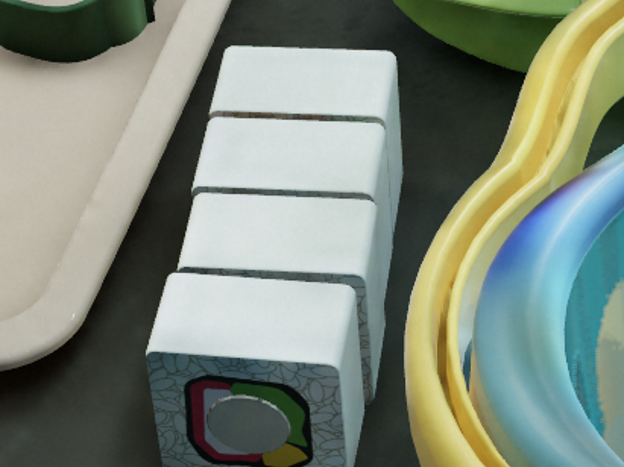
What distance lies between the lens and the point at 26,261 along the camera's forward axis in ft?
1.75

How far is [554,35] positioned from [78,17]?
21.1 centimetres

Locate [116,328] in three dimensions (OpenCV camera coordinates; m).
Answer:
(-0.040, 0.020, 0.522)

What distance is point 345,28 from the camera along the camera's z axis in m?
0.59

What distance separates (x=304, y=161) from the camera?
501 mm

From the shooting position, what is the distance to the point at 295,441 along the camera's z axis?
0.48 m

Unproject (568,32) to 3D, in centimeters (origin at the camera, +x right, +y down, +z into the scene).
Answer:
(3.8, -3.0, 38.2)

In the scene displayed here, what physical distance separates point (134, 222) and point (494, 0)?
9.1 centimetres

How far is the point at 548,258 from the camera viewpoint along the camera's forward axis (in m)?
0.34

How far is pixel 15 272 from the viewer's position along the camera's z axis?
532 mm

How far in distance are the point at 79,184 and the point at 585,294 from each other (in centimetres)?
21.8

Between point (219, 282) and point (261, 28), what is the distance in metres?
0.13

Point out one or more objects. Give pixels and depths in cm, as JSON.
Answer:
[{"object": "blue basket", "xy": [554, 461], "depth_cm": 31.5}, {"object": "green band", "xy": [64, 34], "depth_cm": 57.5}]

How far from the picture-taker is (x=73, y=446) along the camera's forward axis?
0.50m

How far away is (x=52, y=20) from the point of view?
57.2 centimetres
